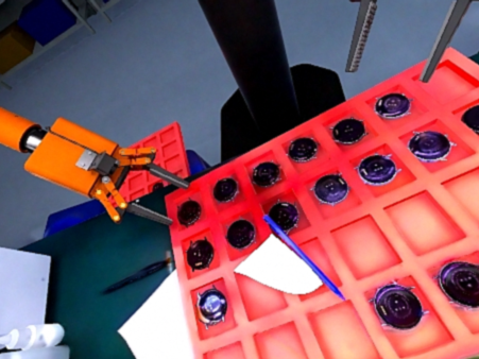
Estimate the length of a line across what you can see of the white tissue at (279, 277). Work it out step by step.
True size: about 7.3 cm
Opposite edges: (254, 251), (296, 294)
Apparent size = sqrt((296 - 254)^2 + (294 - 251)^2) = 60 px
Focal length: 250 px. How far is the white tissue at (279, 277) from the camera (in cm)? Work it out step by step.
Depth = focal length * true size / apparent size = 250 * 7.3 / 60 = 30.4 cm
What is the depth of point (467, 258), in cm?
26.3
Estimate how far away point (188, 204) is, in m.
0.415
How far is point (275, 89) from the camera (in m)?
0.700
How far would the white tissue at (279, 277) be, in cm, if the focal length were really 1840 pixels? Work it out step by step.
Depth = focal length * true size / apparent size = 1840 * 7.3 / 60 = 223.9 cm
